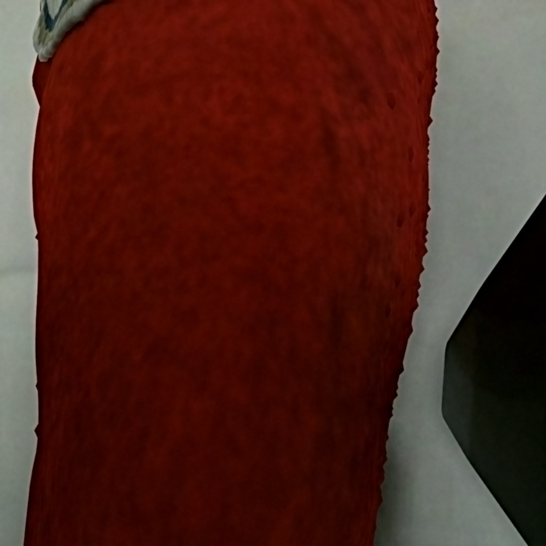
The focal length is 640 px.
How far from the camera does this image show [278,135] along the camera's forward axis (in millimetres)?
76

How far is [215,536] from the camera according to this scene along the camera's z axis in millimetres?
64

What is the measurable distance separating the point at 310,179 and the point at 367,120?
1.4cm

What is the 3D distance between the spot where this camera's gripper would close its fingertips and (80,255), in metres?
0.029

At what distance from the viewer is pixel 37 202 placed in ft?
0.303

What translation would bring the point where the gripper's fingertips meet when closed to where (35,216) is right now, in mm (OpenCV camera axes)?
(-25, -24, 1)

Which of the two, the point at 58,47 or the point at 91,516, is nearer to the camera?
the point at 91,516

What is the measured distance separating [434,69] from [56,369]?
0.271 feet

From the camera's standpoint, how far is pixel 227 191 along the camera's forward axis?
74 millimetres

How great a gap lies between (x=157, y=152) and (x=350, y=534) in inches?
1.90

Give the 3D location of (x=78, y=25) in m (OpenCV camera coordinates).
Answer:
(-0.027, -0.034, 0.087)

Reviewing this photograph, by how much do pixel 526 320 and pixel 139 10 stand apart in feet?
0.198

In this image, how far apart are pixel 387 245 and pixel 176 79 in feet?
0.111

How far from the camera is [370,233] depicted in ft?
0.265

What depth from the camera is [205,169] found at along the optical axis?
2.92 inches

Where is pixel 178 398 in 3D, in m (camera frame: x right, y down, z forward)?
(-0.010, 0.013, 0.068)

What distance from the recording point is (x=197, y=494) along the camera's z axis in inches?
2.56

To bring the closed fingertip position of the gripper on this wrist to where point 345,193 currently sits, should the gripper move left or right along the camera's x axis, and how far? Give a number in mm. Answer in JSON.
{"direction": "right", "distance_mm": 20}

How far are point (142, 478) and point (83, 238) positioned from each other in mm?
30

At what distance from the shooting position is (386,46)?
88mm

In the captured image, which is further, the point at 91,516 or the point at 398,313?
the point at 398,313

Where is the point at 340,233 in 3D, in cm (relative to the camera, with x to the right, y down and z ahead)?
(0.8, -0.5, 7.7)

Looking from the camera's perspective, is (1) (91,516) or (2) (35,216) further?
(2) (35,216)

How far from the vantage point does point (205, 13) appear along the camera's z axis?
0.080m
